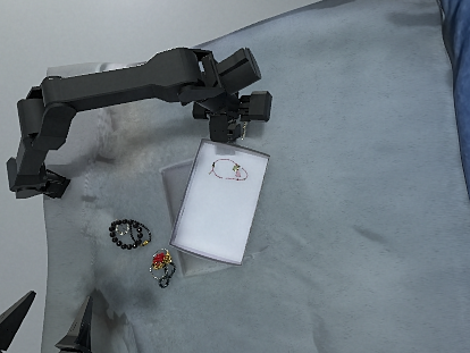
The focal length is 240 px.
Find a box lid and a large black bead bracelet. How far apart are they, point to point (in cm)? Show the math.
Box lid: pixel (223, 232), depth ≈ 65.7 cm
Large black bead bracelet: pixel (135, 244), depth ≈ 65.2 cm
Offset across the image ≈ 23.9 cm
Depth offset = 65.7 - 65.2 = 0.5 cm
Total distance = sqrt(offset across the image^2 + depth offset^2) = sqrt(23.9^2 + 0.5^2) = 23.9 cm
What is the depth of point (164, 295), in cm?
64.2
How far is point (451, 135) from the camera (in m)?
0.69
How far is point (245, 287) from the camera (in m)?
0.64
